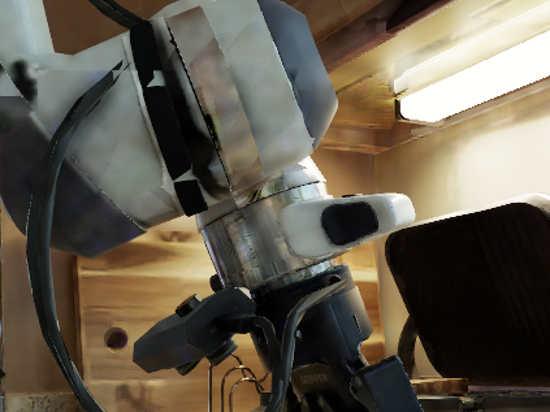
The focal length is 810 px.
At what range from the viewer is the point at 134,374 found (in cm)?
105.6

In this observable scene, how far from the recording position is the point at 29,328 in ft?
3.428

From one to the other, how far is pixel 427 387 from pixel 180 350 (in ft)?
1.256

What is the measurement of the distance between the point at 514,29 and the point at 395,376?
0.606 meters

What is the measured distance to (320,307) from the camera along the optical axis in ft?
1.574

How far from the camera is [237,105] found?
0.395 meters

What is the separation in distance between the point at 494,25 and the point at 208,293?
517 millimetres

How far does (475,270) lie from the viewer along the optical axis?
930 millimetres

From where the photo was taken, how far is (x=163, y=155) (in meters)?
0.394

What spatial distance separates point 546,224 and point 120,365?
1.859 feet

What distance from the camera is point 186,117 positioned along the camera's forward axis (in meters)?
0.395

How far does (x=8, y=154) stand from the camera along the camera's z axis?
1.276 feet

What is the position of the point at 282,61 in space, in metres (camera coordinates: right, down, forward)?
(0.004, -0.067, 0.396)

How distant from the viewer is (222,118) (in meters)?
0.395

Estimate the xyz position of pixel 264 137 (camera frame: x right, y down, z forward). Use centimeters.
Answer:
(-0.5, -3.3, 40.5)

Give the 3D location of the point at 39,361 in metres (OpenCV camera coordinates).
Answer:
(-0.309, 0.206, 1.043)

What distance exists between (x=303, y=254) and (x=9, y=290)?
679 millimetres
